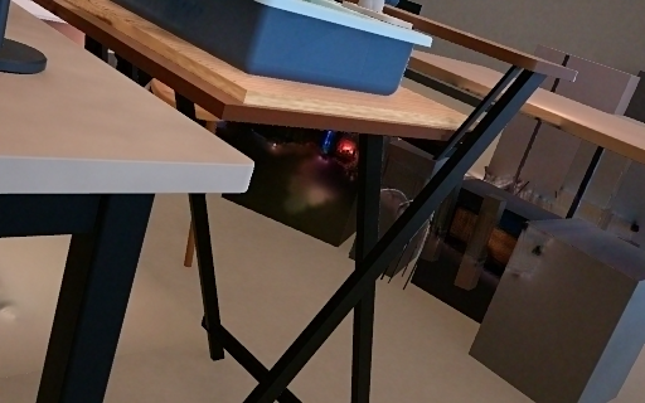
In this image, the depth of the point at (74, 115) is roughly 17.9 in.
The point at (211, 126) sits 72.7 in from the camera.
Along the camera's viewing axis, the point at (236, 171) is 18.4 in out.
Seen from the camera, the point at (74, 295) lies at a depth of 18.4 in.
